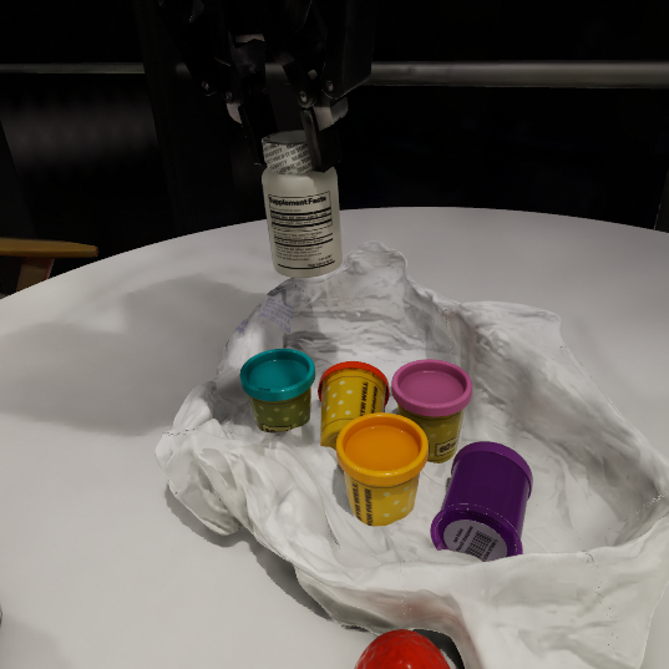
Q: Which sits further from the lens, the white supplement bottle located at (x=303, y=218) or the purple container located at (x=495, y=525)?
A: the white supplement bottle
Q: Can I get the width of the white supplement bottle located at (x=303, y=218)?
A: 4.5cm
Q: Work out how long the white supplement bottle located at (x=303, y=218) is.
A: 6.5cm
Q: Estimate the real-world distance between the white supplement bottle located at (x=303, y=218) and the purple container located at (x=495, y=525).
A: 19.6cm
